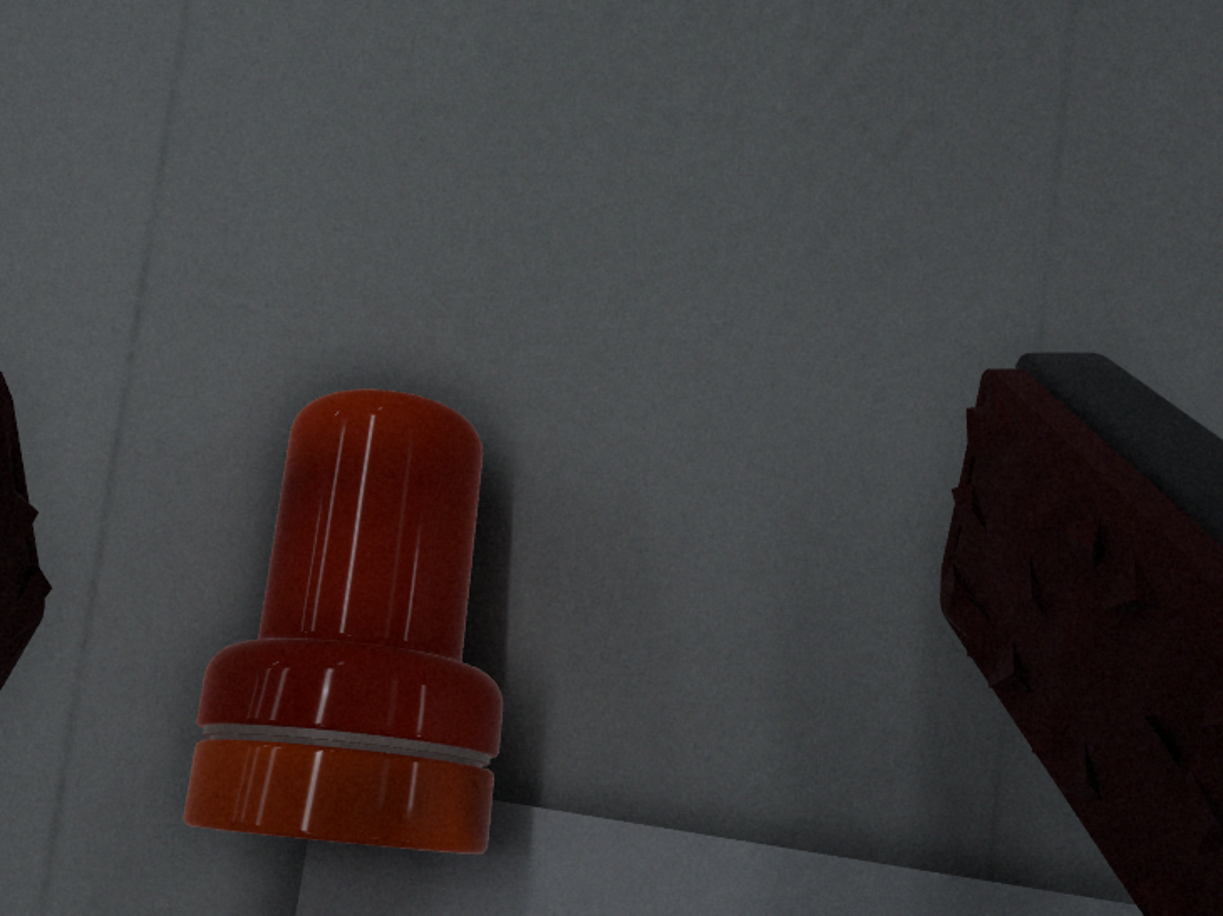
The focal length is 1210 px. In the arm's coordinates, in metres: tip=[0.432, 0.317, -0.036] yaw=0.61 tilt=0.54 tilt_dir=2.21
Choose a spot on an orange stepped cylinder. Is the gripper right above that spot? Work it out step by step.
Orange stepped cylinder: at (379, 484)
Spot straight below the gripper: (495, 524)
Gap right in the picture ≈ -0.009 m
Gap up in the picture ≈ 0.003 m
Picture right, in the arm's axes = (cos(yaw), sin(yaw)) = (cos(0.61), sin(0.61)) = (0.820, 0.573)
Picture up, in the arm's axes = (-sin(yaw), cos(yaw)) = (-0.573, 0.820)
Move = gap right × picture right + gap up × picture up = -0.009 × (0.820, 0.573) + 0.003 × (-0.573, 0.820) = (-0.009, -0.003) m
Target = tip + move = (0.432, 0.317) + (-0.009, -0.003) = (0.423, 0.314) m
Length of the move = √((-0.009)² + (-0.003)²) = 0.009 m
Lined up (within 0.02 m)? 0.009 < 0.02, so yes
